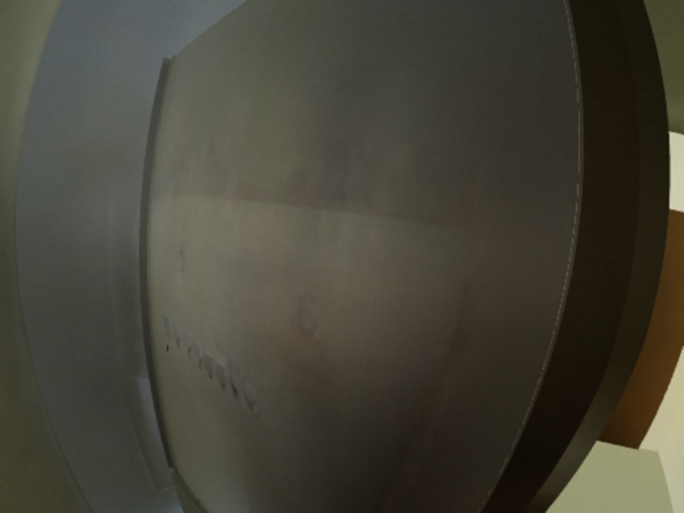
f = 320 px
Which one's nearer, the spot at (x=206, y=368) or the spot at (x=167, y=325)?
A. the spot at (x=167, y=325)
B. the spot at (x=206, y=368)
B.

How far does the camera sit from the spot at (x=199, y=346)?
A. 106 mm
B. 225 mm
C. 50 mm
D. 478 mm
D.

From where this photo was taken, how far away is the spot at (x=0, y=349)?
A. 445 mm
B. 227 mm
C. 318 mm
B.

Say the depth of the spot at (x=213, y=362).
A. 1887 mm
B. 3850 mm
C. 925 mm
D. 453 mm
D.

what is distance between the spot at (x=213, y=362) and the spot at (x=0, y=349)
A. 181 mm
B. 98 mm
C. 336 mm
C.

Are the camera and the spot at (x=219, y=369) separated by more than 300 mm?
A. Yes
B. No
A.

Is the spot at (x=250, y=401) less than 850 mm away from where the picture was taken?
A. No
B. Yes
B.

